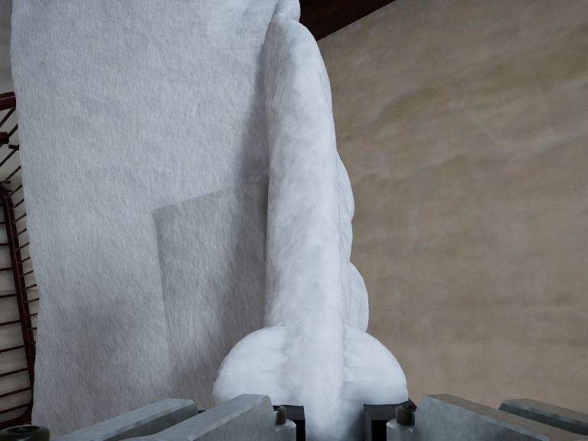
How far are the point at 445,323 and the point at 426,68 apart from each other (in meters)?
0.187

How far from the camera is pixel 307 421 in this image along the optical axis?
0.410ft

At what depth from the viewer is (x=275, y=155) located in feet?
0.531

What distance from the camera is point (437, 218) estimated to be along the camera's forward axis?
1.267ft

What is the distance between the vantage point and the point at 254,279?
21.5 cm

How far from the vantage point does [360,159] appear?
440mm

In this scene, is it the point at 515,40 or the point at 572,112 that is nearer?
the point at 572,112

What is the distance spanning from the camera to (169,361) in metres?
0.270

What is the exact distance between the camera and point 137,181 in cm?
27.9

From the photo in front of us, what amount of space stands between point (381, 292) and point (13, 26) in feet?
1.110

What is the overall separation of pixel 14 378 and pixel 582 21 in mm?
907

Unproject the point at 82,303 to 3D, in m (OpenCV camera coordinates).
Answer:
(-0.124, 0.049, 0.315)

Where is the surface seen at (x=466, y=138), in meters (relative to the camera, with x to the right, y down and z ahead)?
(0.120, -0.057, 0.374)

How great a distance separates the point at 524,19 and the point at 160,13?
23.3 cm

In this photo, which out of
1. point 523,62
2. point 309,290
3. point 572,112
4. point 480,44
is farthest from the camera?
point 480,44

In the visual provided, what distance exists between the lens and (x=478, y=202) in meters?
0.365

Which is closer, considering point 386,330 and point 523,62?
point 523,62
